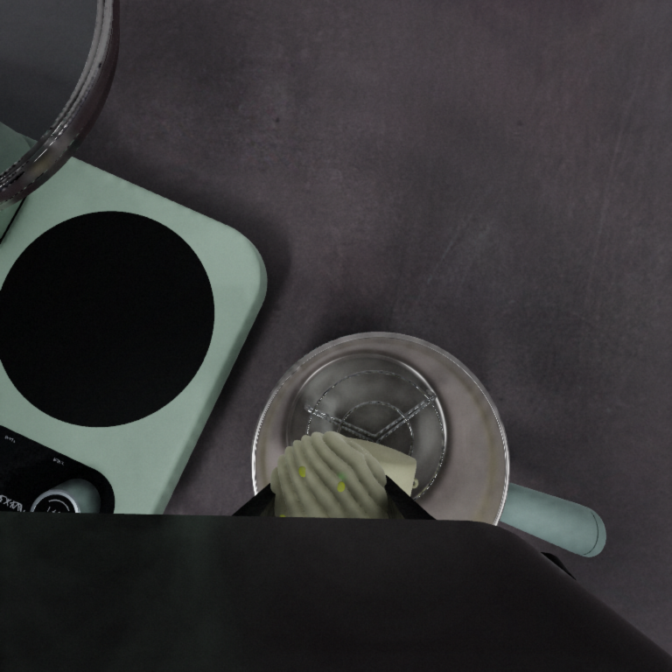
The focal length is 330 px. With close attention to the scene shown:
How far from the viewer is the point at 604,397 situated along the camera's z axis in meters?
0.287

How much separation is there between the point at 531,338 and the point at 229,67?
376mm

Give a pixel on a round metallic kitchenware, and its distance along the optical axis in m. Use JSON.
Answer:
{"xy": [419, 495], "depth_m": 0.244}

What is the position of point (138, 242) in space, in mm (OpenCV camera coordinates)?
(-143, -67, 237)

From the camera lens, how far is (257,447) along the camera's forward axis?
196 mm

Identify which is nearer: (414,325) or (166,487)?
(166,487)

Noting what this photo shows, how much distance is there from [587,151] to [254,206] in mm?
315

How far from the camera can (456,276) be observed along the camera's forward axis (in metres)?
0.295

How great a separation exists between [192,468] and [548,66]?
494 mm

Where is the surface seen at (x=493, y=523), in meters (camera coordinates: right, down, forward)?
(0.092, 0.110, 0.192)

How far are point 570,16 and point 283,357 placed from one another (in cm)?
43.0

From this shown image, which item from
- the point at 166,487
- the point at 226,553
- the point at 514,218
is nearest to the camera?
the point at 226,553

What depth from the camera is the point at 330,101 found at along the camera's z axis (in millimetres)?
308

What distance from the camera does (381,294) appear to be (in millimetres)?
293

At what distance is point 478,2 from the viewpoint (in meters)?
0.318

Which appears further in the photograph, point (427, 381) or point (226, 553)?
point (427, 381)

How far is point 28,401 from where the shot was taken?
226mm

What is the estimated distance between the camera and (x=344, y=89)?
1.015 ft
